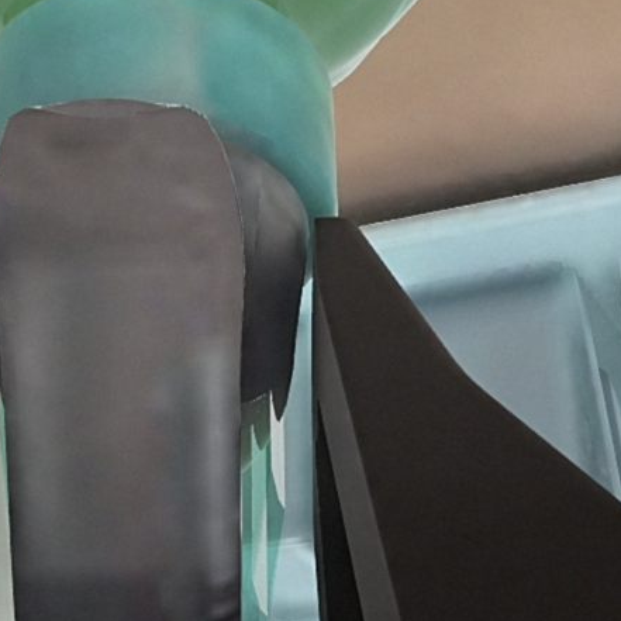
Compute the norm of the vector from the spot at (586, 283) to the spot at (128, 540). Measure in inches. 12.0 inches
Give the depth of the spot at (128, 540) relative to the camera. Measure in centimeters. 10.0 centimeters
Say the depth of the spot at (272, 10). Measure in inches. 5.1 inches
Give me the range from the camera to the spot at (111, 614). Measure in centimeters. 10.2 centimeters
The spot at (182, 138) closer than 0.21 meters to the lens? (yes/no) Yes
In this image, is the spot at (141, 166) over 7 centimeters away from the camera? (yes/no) Yes
